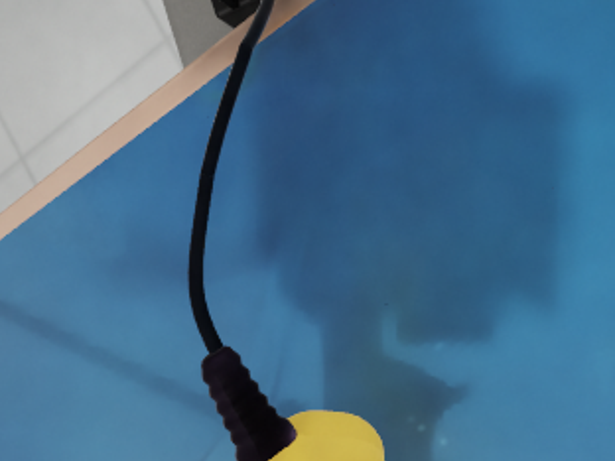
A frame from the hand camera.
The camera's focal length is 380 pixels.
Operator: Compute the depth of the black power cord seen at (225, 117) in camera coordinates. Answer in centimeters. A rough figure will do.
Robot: About 9 centimeters.
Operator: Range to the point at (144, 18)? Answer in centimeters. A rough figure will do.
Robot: Close to 103 centimeters.
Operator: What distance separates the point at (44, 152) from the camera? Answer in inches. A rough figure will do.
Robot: Estimated at 48 inches.
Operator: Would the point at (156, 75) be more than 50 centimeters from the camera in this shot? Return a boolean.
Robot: true
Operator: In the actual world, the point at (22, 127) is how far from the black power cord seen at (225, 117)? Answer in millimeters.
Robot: Looks like 1426 millimeters.
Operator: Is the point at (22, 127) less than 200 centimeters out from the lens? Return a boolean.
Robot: true
